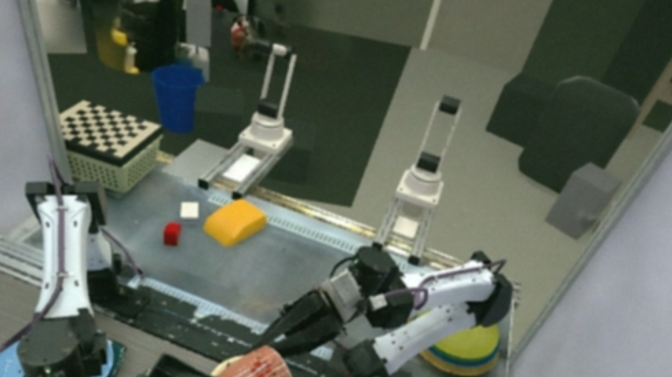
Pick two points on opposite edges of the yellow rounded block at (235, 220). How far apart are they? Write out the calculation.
Real size ≈ 14.4 cm
Endpoints: (210, 235), (257, 209)
Apparent size = √((257 − 210)² + (235 − 209)²) = 54 px
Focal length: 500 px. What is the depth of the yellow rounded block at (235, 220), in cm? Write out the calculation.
Distance = focal length × real size ÷ apparent size = 500 × 14.4 ÷ 54 = 133.3 cm
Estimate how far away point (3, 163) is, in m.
1.127
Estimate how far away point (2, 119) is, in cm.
108.3
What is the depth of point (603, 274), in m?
0.874
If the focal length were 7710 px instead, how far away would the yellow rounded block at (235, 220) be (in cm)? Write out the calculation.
Distance = focal length × real size ÷ apparent size = 7710 × 14.4 ÷ 54 = 2056.0 cm
